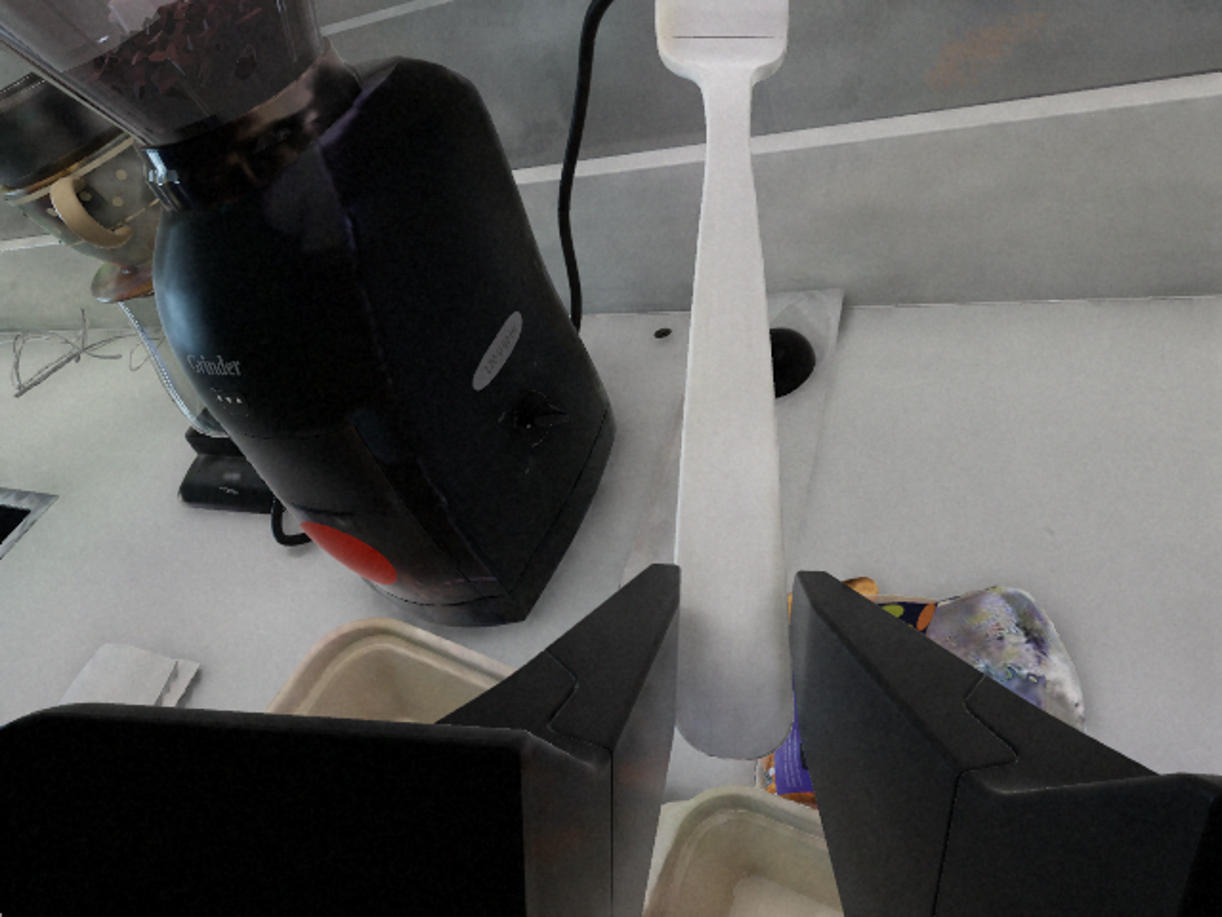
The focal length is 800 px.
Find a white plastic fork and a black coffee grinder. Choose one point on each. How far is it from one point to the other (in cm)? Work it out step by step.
White plastic fork: at (716, 484), depth ≈ 11.9 cm
Black coffee grinder: at (463, 384), depth ≈ 32.7 cm
Gap in the image plane ≈ 8.3 cm
Depth gap = 32.7 - 11.9 = 20.8 cm
Total distance = sqrt(gap in the image plane^2 + depth gap^2) = sqrt(8.3^2 + 20.8^2) = 22.4 cm
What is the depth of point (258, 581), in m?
0.488
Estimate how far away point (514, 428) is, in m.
0.364
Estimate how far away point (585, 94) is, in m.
0.355
